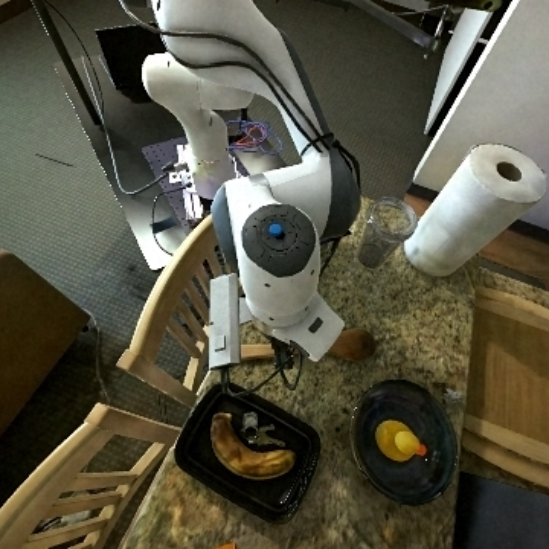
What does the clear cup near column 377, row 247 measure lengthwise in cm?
16.0

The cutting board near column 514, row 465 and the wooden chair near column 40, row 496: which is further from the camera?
cutting board

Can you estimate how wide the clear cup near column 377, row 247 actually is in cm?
9.7

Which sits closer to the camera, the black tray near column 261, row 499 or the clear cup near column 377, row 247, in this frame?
black tray

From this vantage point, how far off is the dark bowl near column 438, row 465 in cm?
55.2

